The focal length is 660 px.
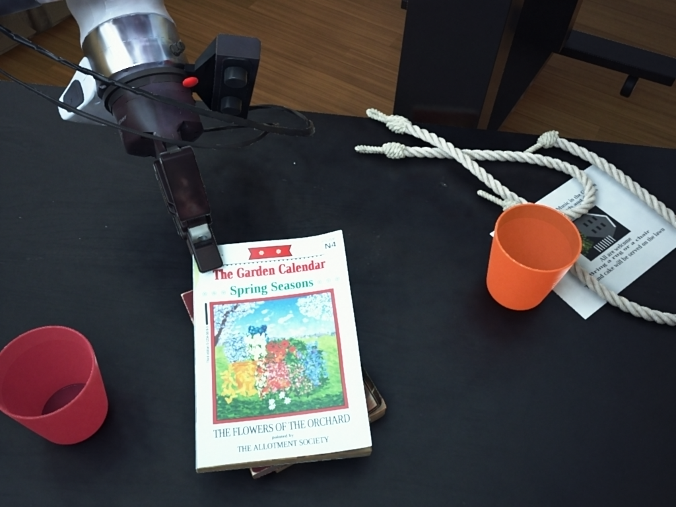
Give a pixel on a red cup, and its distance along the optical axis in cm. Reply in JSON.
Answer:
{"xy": [47, 376], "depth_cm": 54.8}

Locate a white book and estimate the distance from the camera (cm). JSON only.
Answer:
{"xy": [259, 351], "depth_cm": 54.3}

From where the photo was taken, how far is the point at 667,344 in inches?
24.30

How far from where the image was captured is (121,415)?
559 millimetres

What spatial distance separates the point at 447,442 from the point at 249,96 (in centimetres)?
37.2

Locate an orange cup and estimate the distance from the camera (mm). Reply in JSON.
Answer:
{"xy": [521, 250], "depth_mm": 645}

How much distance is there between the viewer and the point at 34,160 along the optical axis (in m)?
0.726

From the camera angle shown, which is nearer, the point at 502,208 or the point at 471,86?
the point at 502,208

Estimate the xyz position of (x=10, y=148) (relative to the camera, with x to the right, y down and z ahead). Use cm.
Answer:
(-36.6, -11.7, 73.5)

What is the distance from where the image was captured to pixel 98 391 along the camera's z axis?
512mm

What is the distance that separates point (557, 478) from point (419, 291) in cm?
20.6

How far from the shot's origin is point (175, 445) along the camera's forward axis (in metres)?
0.546

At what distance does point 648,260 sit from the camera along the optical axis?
0.671m

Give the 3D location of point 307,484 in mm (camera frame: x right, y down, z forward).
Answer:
(-24, 187, 530)

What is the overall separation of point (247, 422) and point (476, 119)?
0.693m

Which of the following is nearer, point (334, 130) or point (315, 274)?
point (315, 274)

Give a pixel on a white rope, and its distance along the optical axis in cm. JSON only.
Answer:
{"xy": [447, 152], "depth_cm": 72.9}

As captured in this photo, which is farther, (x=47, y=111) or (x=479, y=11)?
(x=479, y=11)

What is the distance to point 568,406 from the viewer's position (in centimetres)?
57.8

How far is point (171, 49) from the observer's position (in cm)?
57.9

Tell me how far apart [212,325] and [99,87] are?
233mm
